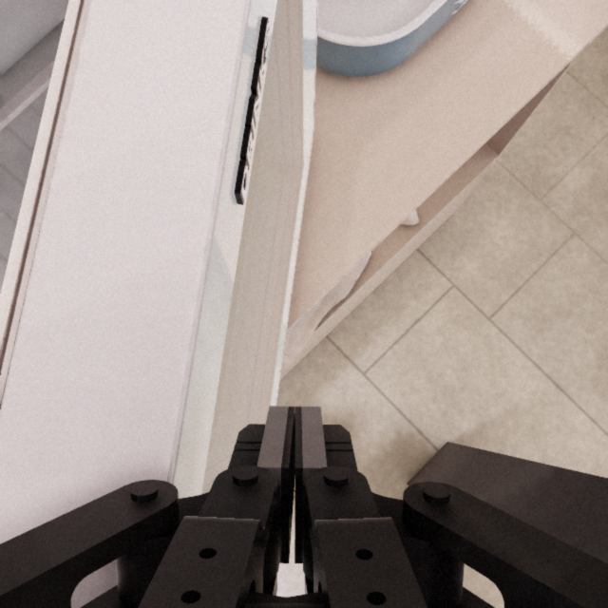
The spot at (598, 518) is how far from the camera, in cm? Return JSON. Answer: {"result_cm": 62.9}
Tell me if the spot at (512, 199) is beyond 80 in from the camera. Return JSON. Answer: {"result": false}
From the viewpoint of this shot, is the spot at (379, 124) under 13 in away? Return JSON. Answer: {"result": false}
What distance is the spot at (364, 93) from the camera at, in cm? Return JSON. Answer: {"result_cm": 63.8}
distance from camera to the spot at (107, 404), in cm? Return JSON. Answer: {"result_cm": 12.7}
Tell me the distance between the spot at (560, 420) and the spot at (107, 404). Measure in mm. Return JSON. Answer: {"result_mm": 1496}
